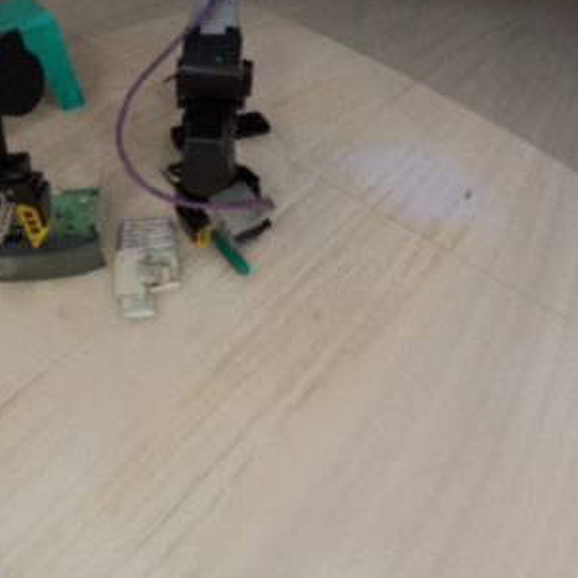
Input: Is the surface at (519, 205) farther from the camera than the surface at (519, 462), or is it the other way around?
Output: The surface at (519, 205).
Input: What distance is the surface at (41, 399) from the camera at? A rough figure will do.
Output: 49 cm.
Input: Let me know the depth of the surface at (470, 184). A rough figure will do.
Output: 81 cm.
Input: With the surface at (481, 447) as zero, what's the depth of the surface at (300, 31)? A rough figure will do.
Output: 67 cm.
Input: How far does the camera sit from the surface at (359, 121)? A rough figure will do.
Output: 90 cm.
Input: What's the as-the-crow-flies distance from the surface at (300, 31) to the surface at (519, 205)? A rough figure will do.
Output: 88 cm.
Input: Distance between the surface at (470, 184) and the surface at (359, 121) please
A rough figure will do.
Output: 29 cm.
